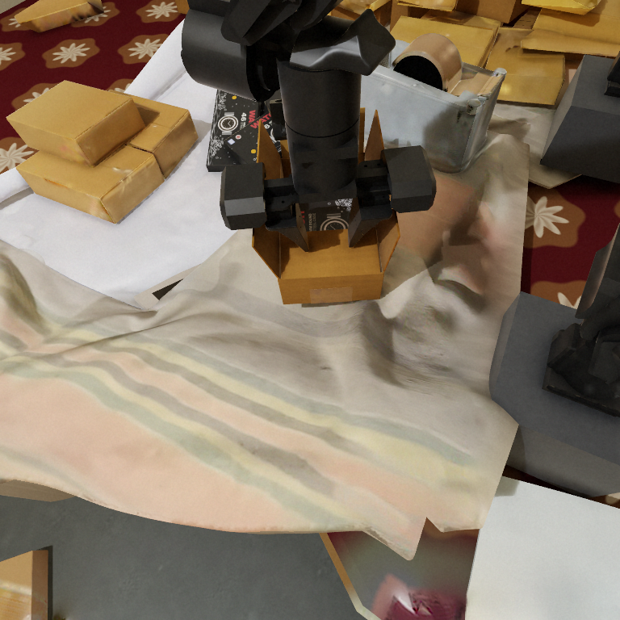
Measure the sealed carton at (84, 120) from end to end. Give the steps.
Real size ≈ 17.4 cm
Opposite edges: (38, 150), (124, 95)
Apparent size = √((124 − 38)² + (150 − 95)²) = 102 px
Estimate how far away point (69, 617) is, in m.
0.80
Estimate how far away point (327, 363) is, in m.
0.42
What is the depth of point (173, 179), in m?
0.70
